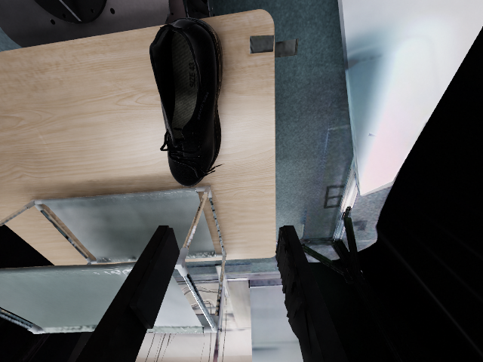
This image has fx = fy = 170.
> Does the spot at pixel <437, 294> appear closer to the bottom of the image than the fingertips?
Yes
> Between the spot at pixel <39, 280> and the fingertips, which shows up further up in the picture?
The fingertips
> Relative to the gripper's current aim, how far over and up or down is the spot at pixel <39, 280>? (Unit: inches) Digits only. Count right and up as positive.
(-13.2, -7.7)
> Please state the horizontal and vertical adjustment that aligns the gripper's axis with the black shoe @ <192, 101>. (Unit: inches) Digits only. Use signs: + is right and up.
(-2.9, 2.7)
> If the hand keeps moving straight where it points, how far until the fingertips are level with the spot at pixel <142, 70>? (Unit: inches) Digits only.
10.2
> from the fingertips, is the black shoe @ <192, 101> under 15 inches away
Yes
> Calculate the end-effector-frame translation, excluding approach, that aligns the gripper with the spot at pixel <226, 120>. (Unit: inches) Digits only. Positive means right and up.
(-0.7, 1.3)
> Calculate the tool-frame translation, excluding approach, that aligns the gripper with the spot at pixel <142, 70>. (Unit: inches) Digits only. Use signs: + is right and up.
(-6.2, 4.5)
